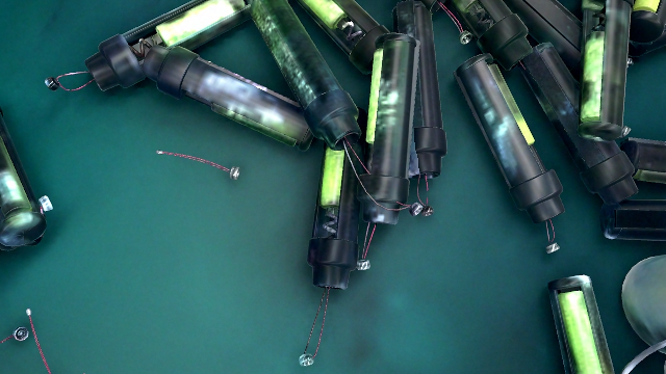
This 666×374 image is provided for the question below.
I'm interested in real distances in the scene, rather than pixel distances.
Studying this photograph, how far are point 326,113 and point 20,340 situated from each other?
0.650 ft

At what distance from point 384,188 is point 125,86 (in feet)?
0.510

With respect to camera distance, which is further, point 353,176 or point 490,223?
point 490,223

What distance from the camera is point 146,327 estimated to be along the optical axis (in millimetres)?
345

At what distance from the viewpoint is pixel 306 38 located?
0.354 metres

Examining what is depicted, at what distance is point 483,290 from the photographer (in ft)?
1.204

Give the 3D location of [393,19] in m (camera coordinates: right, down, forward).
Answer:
(0.035, -0.098, 0.372)

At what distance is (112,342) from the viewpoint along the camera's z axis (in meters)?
0.342

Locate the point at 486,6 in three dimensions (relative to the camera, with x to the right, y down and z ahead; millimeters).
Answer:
(88, -104, 367)

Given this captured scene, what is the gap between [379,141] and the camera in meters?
0.335

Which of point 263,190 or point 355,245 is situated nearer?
point 355,245

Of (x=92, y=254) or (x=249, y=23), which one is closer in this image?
(x=92, y=254)

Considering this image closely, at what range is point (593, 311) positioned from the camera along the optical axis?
34.2 cm

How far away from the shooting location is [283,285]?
0.356 m

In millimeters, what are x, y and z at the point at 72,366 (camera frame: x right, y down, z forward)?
(-138, 95, 338)

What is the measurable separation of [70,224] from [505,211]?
248 millimetres

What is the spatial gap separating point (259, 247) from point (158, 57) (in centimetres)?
11.9

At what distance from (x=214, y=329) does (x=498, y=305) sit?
16.1 cm

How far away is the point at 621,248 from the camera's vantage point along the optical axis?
380 mm

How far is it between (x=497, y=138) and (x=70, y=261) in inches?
9.71

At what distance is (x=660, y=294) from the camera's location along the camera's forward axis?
1.085 feet
